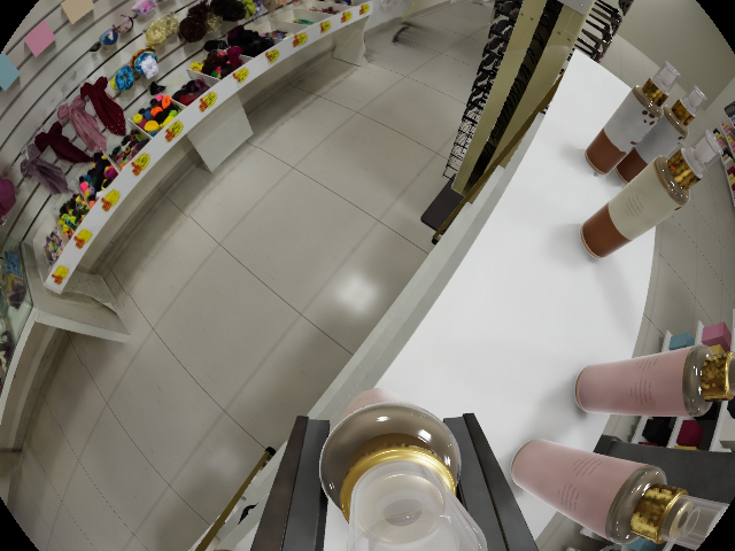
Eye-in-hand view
The pink spray bottle located at column 364, row 435 — depth in m? Round it. Format: JSON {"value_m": 0.07}
Please estimate how far point column 547, row 493 lies from the pink spray bottle located at column 364, row 435. Measure in m. Round it. Format: JSON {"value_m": 0.15}
Which sits in front relative to the camera, point column 608, row 411 or point column 497, row 480? Format: JSON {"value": "point column 497, row 480"}
Depth estimate for point column 667, row 161, please. Measure in m. Round it. Format: JSON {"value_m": 0.12}
